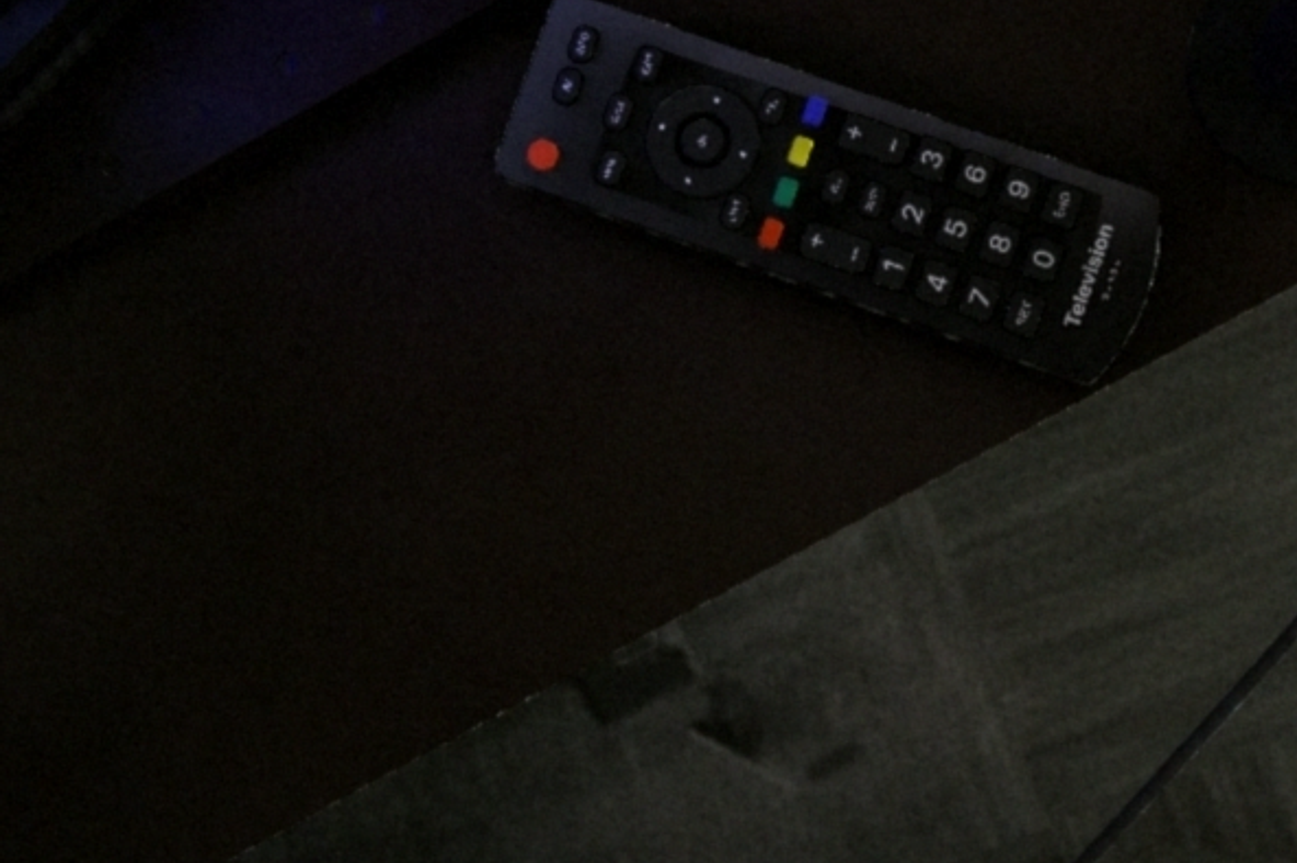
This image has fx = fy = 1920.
Width-wise, the remote control comes in at 5.0 cm.
Measured end to end, the remote control is approximately 16.1 cm.
